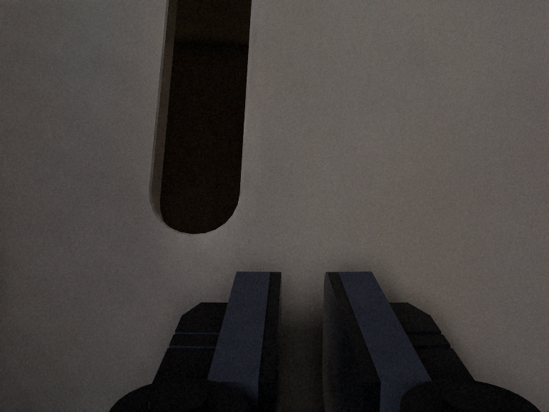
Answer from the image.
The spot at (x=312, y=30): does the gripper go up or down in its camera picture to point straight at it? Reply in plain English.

Per the wrist feed, pointing the jaws at the spot at (x=312, y=30) needs a move up.

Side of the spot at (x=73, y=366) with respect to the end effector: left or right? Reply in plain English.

In this image, the spot at (x=73, y=366) sits on the gripper's left.

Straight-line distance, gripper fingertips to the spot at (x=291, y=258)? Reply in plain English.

The Euclidean distance from the gripper fingertips to the spot at (x=291, y=258) is 1.0 inches.

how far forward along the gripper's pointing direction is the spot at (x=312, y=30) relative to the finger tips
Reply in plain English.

Only counting the approach direction, the spot at (x=312, y=30) is forward of the fingertip plane by 1.7 inches.

